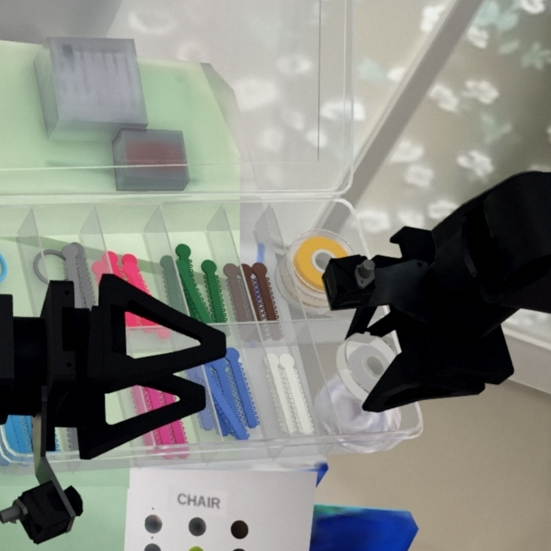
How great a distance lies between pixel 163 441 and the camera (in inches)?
82.80

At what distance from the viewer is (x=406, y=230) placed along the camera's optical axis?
2.068 m

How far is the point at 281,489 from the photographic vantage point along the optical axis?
2133 millimetres

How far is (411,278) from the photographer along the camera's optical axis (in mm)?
2041

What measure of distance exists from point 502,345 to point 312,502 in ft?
0.573

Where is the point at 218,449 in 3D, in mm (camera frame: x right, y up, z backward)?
(-37, -111, -2083)

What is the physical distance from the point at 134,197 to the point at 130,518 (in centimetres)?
23.5

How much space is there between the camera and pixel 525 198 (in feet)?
6.538

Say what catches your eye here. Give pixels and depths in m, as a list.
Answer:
- dental tray table (219, 547): 2.108 m
- white ligature stick (301, 414): 2.152 m
- clear plastic storage box (185, 60): 2.169 m
- brown ligature stick (260, 269): 2.200 m
- blue ligature stick (219, 398): 2.131 m

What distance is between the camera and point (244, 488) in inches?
83.55

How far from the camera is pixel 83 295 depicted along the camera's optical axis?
83.92 inches

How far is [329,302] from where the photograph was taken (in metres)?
2.008

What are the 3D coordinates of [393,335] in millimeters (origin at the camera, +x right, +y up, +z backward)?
(79, -40, -2173)

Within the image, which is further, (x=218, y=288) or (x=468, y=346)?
(x=218, y=288)

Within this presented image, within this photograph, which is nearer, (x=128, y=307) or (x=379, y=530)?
(x=128, y=307)

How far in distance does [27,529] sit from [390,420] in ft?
1.307

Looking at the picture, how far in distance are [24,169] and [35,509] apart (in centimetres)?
36.8
